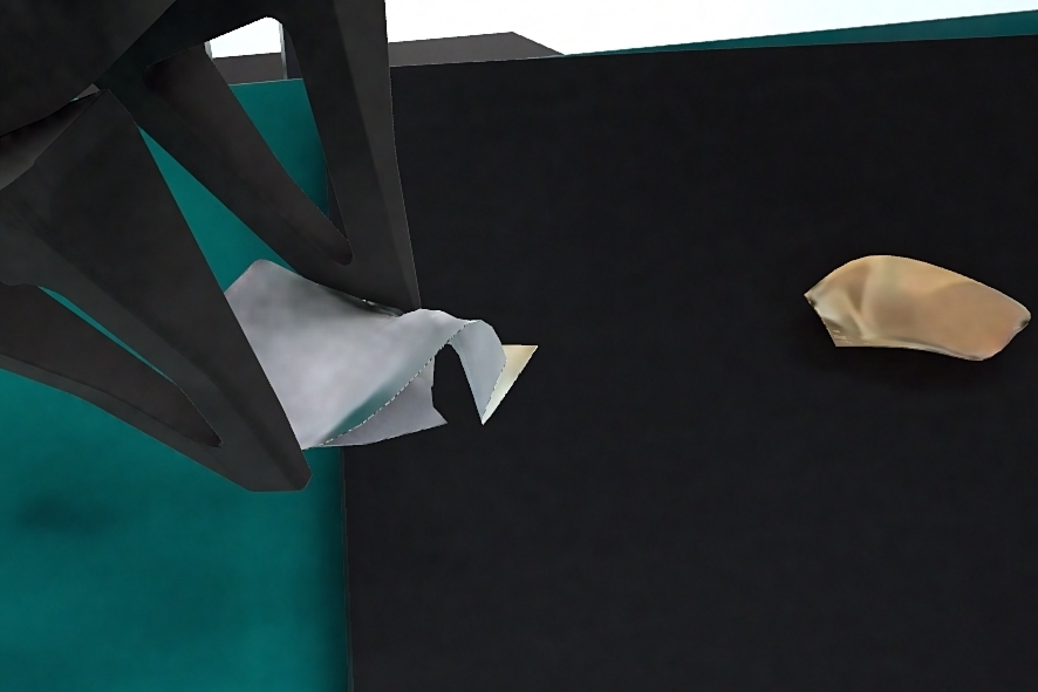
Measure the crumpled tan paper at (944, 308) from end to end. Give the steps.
Actual span ≈ 4.8 cm
Edges: (804, 294), (1030, 318)
Apparent span = √((1030 - 804)² + (318 - 294)²) = 227 px
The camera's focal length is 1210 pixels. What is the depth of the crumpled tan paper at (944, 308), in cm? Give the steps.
Depth = focal length · actual span / apparent span = 1210 · 4.8 / 227 = 25.6 cm
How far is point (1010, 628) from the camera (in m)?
0.231
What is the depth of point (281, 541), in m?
0.254
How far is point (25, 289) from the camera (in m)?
0.188
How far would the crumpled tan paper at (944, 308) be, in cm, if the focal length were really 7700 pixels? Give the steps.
Depth = focal length · actual span / apparent span = 7700 · 4.8 / 227 = 162.8 cm
